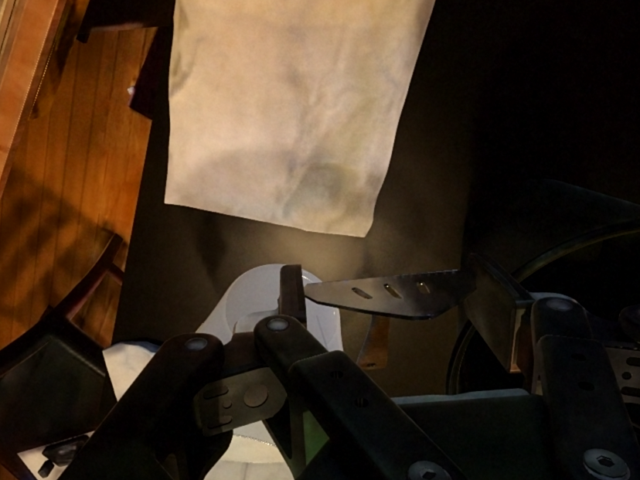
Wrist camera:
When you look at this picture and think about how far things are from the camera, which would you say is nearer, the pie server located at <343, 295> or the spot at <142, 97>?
pie server located at <343, 295>

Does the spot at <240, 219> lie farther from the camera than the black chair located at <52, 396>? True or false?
false

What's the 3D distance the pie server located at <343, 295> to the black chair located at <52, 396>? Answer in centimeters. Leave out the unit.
128.4

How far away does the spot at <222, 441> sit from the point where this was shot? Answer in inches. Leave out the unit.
4.7

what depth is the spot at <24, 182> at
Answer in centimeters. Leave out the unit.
148.7

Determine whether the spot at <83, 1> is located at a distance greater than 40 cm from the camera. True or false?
true

